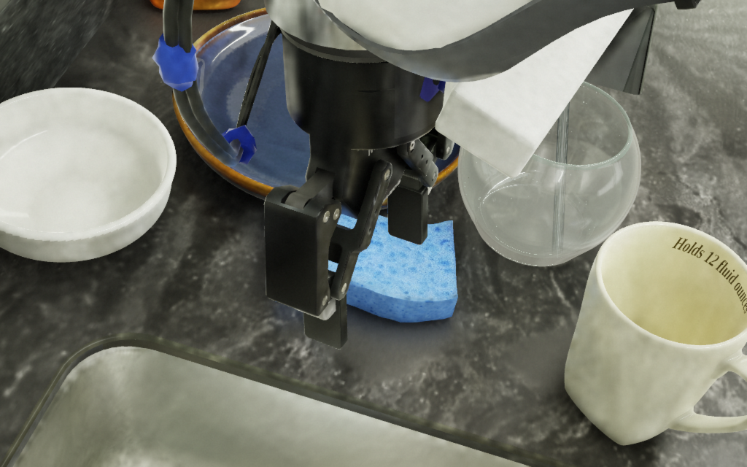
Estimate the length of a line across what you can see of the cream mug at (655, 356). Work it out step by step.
Physical size: about 12.5 cm
Opposite edges: (655, 221), (655, 436)
Size in pixels = 436 - 221 = 215 px
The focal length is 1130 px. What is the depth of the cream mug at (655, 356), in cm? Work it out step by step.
Distance = focal length * physical size / size in pixels = 1130 * 12.5 / 215 = 65.7 cm
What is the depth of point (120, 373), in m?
0.708
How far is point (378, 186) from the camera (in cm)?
52.1
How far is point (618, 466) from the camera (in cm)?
66.5
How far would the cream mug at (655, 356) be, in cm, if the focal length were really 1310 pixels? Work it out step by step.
Distance = focal length * physical size / size in pixels = 1310 * 12.5 / 215 = 76.2 cm
